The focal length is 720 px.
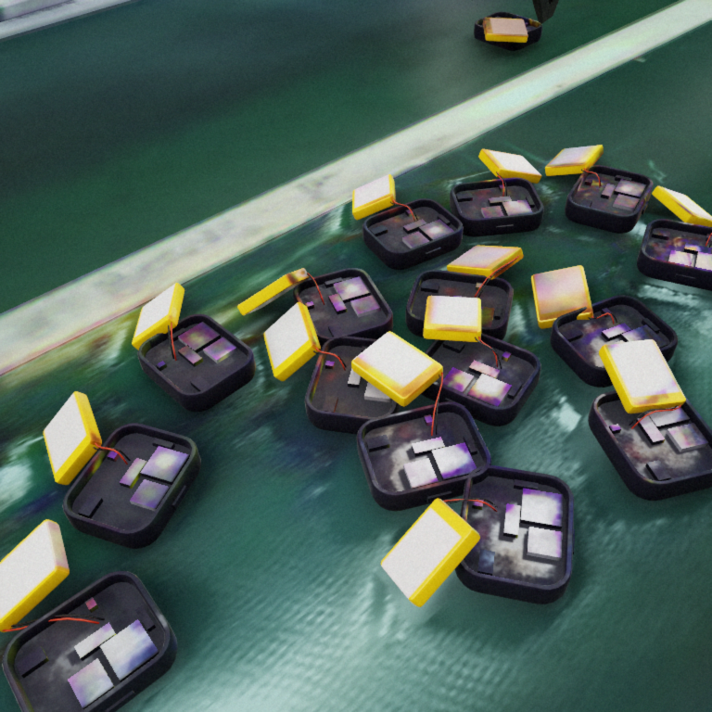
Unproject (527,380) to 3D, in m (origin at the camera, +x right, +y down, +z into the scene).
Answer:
(0.076, 0.011, 0.318)

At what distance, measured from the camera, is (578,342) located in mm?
340

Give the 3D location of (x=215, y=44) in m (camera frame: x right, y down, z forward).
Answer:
(-0.127, -0.282, 0.647)

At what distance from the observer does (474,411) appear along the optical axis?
1.033 ft

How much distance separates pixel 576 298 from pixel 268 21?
474mm

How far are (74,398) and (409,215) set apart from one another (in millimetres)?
212

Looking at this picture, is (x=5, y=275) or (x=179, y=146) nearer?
(x=5, y=275)

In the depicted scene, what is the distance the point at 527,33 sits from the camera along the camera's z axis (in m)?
0.576

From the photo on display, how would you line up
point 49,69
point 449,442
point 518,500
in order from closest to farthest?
point 518,500
point 449,442
point 49,69

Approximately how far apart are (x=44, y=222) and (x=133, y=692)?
319mm

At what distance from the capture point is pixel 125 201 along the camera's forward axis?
0.467m

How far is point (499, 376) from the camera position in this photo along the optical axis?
0.327m

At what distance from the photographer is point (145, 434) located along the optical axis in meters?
0.312

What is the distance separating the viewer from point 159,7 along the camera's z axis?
28.38 inches

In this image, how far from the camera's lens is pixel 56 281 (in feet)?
1.348

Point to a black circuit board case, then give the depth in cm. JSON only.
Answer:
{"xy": [515, 26], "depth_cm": 58.1}

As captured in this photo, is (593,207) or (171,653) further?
(593,207)

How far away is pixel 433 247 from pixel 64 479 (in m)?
0.221
